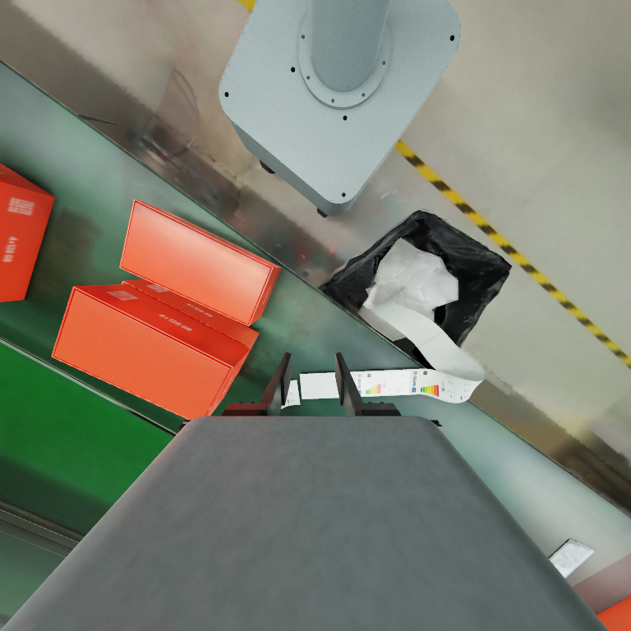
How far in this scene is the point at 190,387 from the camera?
21.1 cm

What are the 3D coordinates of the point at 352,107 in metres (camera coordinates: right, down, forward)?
(0.108, -0.602, 0.527)

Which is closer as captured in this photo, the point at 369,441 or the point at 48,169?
the point at 369,441

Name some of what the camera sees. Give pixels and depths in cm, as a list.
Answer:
- white label strip (452, 386): 29.5 cm
- white sticker (568, 553): 43.3 cm

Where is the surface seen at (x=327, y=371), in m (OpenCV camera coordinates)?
(0.022, 0.102, 0.330)

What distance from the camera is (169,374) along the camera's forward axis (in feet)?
0.68

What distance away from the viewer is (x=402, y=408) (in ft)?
1.14

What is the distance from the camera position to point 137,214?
0.22m

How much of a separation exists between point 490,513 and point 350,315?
9.95 inches

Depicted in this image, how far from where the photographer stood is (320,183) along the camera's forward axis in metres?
0.58

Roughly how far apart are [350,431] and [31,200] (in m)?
0.49

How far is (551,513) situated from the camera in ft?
1.34

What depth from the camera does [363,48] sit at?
0.42 m

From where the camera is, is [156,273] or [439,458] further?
[156,273]

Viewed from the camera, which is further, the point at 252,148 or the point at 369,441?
the point at 252,148

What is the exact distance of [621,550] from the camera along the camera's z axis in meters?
0.43

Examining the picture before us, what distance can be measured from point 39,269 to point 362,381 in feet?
1.84

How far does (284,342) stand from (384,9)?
2.344 ft
